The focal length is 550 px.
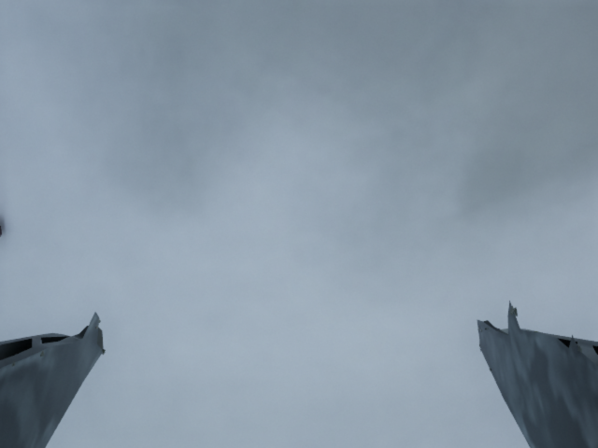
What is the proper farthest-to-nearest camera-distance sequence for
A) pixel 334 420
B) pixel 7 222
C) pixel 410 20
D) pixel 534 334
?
pixel 334 420 > pixel 7 222 > pixel 410 20 > pixel 534 334

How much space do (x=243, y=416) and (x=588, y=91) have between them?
0.456 ft

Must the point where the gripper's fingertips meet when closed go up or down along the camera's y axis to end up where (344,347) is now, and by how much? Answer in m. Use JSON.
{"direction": "down", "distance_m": 0.022}

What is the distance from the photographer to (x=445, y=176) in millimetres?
144

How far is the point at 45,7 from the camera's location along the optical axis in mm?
123

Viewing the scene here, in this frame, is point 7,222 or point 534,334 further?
point 7,222

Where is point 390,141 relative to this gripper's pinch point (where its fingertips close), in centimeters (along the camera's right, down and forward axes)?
(2.5, -3.7, 2.6)

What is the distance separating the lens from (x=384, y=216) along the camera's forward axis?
148 millimetres

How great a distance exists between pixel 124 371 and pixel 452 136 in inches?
4.72

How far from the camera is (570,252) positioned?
15.5 cm

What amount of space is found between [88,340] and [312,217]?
66mm

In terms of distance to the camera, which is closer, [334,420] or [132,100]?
[132,100]

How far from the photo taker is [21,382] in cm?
8.1

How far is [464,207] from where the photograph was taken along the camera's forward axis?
148 mm

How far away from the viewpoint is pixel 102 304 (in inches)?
6.28

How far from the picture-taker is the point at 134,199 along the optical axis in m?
0.145

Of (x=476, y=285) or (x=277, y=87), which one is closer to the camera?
(x=277, y=87)

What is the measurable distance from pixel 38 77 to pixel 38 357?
74 mm

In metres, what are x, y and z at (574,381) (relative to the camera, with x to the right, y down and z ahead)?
(0.038, 0.022, 0.076)

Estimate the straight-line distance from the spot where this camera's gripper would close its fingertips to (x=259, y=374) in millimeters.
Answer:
69

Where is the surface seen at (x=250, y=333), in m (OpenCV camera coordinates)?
(-0.014, 0.033, 0.166)

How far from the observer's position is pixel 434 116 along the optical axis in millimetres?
136

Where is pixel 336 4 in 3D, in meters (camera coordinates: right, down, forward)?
(0.009, -0.050, 0.124)

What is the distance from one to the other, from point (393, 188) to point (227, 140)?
0.045 m

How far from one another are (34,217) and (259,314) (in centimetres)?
6.7

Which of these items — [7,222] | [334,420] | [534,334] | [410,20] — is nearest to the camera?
[534,334]

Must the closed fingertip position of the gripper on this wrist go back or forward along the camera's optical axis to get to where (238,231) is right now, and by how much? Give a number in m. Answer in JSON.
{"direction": "forward", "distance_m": 0.037}
